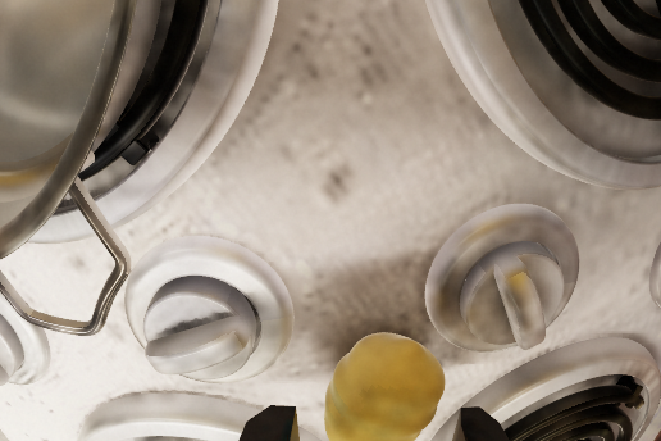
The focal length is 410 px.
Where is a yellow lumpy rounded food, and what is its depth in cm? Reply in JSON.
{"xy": [384, 373], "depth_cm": 10.8}
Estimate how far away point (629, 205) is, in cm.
11.9
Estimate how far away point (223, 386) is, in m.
0.139
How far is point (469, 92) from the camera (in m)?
0.098
